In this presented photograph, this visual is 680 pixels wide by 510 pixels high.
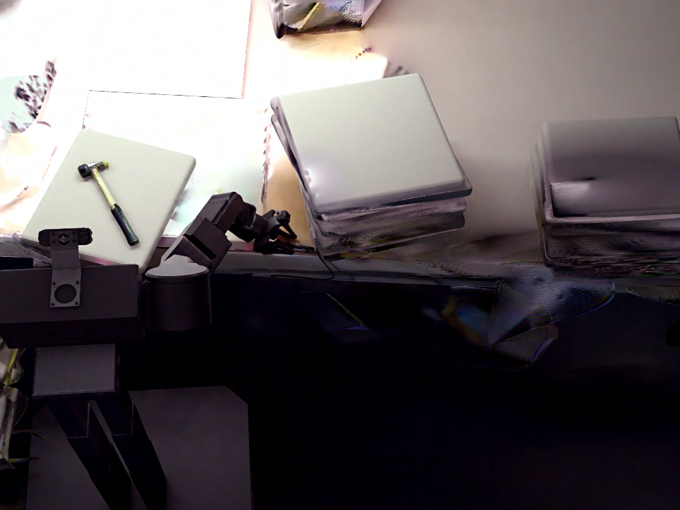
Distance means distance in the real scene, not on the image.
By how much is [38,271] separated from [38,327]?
0.349 feet

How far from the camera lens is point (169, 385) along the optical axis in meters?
3.084

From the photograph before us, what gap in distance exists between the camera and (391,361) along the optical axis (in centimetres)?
315.9

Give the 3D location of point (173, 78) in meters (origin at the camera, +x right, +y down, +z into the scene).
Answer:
(-0.472, -0.502, 2.802)

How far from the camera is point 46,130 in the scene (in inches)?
106.06

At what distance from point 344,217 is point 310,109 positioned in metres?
0.289

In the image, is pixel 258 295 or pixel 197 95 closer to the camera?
pixel 197 95

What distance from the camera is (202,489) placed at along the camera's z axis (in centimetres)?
269.5

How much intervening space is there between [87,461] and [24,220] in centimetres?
68.4

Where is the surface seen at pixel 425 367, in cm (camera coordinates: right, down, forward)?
(27.3, 36.0, 315.5)

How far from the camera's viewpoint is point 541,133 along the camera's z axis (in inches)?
100.77

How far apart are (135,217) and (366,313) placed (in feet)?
3.180

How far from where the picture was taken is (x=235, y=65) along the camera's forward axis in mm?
2832

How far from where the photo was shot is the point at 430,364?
10.371ft

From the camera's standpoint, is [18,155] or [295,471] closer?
[18,155]

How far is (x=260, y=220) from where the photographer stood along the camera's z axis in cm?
248.5

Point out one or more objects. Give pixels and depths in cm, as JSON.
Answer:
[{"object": "pale grey rectangular slab", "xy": [388, 123], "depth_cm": 238.3}, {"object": "hammer", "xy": [123, 222], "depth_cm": 251.1}]

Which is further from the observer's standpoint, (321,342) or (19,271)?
(321,342)
